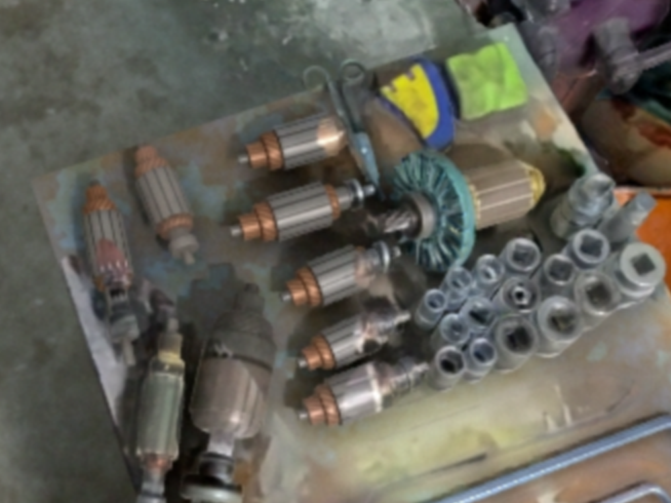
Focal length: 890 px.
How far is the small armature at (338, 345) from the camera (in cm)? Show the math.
Actual size ≈ 8.3 cm
Edges: (297, 364), (409, 313)
Size in pixels = √((409 − 297)² + (364 − 313)²) = 123 px
Depth = focal length × actual size ÷ size in pixels = 890 × 8.3 ÷ 123 = 60.1 cm
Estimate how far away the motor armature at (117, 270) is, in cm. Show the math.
Actual size ≈ 2.9 cm
Edges: (90, 276), (133, 268)
Size in pixels = √((133 − 90)² + (276 − 268)²) = 44 px
Depth = focal length × actual size ÷ size in pixels = 890 × 2.9 ÷ 44 = 58.7 cm
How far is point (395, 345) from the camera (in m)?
0.606
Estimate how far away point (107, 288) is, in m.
0.591
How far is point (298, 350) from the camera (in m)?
0.603
